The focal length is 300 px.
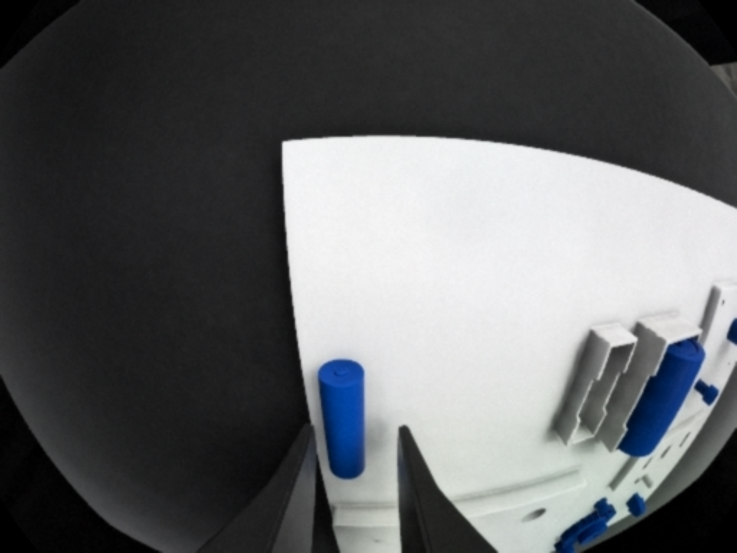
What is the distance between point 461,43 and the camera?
69mm

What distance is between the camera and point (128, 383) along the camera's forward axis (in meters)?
0.110

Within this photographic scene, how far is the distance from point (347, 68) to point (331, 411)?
104 mm

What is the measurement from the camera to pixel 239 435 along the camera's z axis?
0.382ft

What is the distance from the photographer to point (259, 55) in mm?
70

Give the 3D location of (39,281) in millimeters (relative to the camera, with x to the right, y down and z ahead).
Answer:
(-187, 3, 93)

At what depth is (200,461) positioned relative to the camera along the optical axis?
4.96 inches

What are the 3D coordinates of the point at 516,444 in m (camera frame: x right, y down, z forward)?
(0.069, 0.078, 0.111)

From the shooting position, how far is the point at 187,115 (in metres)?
0.075

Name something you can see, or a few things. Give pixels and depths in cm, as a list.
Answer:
- thin blue cylinder (346,418): 8.5 cm
- thick blue cylinder (657,408): 7.6 cm

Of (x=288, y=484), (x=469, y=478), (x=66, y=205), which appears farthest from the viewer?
(x=469, y=478)

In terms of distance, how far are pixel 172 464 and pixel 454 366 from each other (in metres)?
0.178

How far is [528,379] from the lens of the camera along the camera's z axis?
0.099m

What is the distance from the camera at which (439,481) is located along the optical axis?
11.8 centimetres

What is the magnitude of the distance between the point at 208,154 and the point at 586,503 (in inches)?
13.18

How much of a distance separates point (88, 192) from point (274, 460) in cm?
15.0

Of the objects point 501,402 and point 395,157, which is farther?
point 501,402

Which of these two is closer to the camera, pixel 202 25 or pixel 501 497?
pixel 202 25
